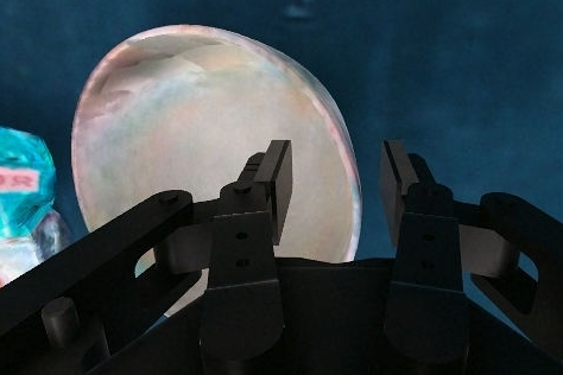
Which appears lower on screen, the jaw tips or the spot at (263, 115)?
the jaw tips
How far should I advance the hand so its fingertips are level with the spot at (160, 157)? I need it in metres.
0.037m
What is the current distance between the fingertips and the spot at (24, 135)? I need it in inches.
6.6in
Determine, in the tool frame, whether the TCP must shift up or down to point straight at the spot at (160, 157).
down
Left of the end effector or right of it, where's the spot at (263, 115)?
left
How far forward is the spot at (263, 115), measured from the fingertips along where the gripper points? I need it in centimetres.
3.9cm
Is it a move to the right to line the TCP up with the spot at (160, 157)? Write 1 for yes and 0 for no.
0
